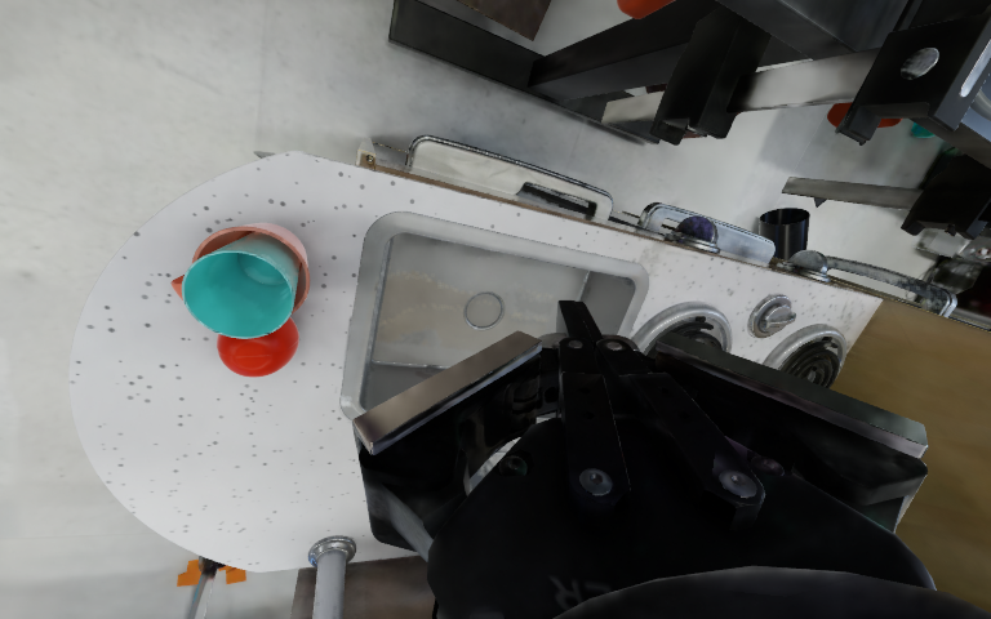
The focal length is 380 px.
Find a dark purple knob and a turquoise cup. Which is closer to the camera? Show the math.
Dark purple knob: pixel (709, 236), depth ≈ 40.0 cm
Turquoise cup: pixel (266, 285), depth ≈ 25.4 cm
Comparison: 25.4 < 40.0
Closer to the camera: turquoise cup
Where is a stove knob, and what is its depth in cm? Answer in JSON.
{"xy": [785, 316], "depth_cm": 41.0}
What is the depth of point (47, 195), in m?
0.634
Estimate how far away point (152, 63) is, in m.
0.605
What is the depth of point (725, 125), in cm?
20.9
